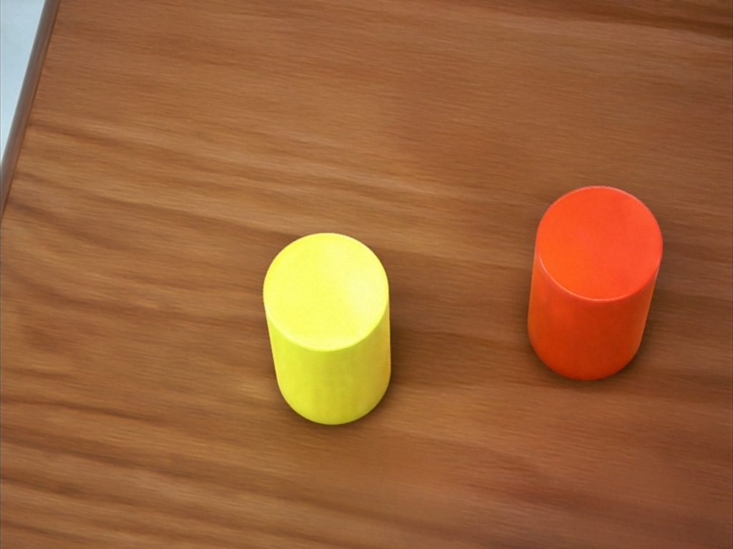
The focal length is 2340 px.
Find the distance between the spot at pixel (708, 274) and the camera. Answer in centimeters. The spot at pixel (708, 274) sits about 61.3 centimetres away.
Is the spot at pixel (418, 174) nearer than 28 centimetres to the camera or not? Nope
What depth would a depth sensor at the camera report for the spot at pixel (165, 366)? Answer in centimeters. Estimated at 60.8 centimetres.
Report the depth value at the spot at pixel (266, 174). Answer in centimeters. Roughly 62.6 centimetres.
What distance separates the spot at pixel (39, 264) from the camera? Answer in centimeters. Looks like 61.9 centimetres.
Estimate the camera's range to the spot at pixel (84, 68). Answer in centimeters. The spot at pixel (84, 68) sits about 63.9 centimetres away.
